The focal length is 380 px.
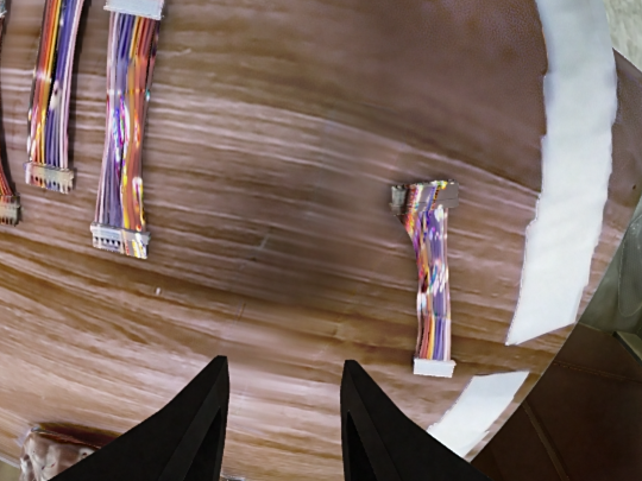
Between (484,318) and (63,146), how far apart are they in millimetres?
212

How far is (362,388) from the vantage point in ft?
0.273

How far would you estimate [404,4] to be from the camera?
121 mm

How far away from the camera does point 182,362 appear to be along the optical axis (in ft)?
0.601

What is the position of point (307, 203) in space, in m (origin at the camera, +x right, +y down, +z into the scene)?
(-0.005, -0.015, 0.152)

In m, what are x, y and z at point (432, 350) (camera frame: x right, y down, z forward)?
(0.058, 0.056, 0.185)

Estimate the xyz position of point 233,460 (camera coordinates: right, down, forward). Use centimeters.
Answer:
(-5.6, 14.8, 22.4)

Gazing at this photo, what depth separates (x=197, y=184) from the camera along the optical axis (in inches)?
5.71

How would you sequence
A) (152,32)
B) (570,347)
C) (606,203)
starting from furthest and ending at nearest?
(570,347) → (606,203) → (152,32)

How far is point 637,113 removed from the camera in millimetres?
142

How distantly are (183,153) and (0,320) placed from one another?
16.0cm

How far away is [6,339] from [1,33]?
0.175 m

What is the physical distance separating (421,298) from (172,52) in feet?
0.487

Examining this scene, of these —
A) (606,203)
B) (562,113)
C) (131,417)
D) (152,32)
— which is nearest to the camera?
(152,32)

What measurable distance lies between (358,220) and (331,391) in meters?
0.100

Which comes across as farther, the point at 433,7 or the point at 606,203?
the point at 606,203

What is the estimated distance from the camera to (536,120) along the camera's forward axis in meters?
0.143

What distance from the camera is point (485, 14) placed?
0.405ft

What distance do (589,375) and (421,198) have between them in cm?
87.9

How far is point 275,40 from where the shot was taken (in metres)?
0.125

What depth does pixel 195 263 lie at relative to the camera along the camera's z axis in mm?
159

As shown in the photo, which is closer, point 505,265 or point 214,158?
point 214,158
